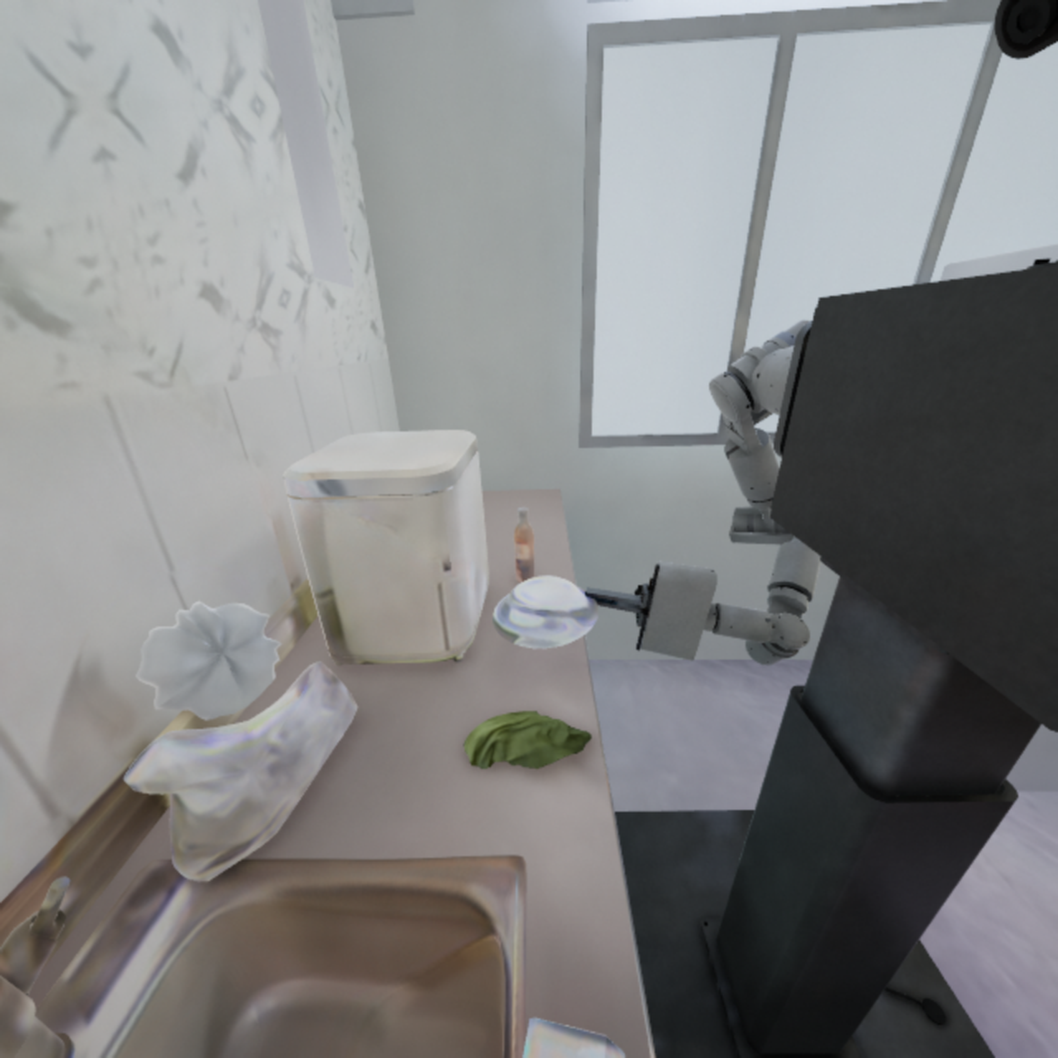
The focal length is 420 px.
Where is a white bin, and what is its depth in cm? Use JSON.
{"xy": [386, 524], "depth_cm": 57.8}
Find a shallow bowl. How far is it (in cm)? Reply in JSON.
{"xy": [529, 602], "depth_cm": 65.4}
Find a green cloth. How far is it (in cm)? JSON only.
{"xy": [500, 741], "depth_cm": 53.0}
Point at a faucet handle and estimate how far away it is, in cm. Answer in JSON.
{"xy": [20, 956], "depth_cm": 30.1}
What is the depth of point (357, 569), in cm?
60.5
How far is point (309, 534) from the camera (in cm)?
58.5
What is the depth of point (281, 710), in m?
0.476
